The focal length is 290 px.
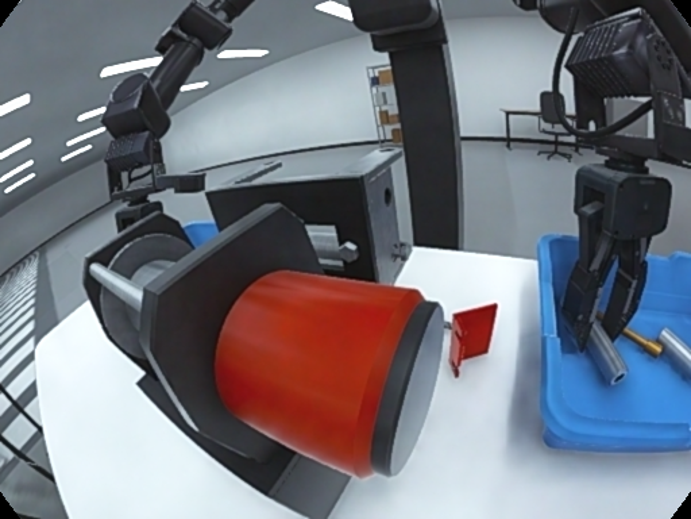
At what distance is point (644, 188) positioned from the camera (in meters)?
0.12

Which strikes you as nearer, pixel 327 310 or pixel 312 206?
pixel 327 310

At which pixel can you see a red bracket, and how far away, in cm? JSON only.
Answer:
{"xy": [475, 331], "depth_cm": 23.0}

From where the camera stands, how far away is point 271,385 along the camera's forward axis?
6.6 cm

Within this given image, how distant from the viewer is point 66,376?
0.29 meters

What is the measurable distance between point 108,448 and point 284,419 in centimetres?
32.9

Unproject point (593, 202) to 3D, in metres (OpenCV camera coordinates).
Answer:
(0.200, -0.046, 0.167)

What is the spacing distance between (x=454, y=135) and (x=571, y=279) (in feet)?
1.95

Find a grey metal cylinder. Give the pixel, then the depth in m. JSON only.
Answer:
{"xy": [613, 365], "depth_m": 0.162}

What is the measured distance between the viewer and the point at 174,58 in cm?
38.5

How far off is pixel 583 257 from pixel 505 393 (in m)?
0.13

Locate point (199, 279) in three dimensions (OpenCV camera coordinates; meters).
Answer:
(-0.041, 0.006, 0.074)

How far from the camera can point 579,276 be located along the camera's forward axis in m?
0.18

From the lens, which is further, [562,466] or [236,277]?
[562,466]

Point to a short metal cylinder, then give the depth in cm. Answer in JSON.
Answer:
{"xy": [659, 341], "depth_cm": 15.9}

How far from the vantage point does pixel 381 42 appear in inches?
22.17

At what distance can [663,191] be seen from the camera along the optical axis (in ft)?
0.38

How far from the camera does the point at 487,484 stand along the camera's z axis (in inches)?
5.65

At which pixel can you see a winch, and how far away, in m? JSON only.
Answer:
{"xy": [321, 411], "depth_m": 0.059}

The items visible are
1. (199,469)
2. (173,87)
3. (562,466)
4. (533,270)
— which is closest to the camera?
(562,466)

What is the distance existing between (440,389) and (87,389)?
1.555 feet
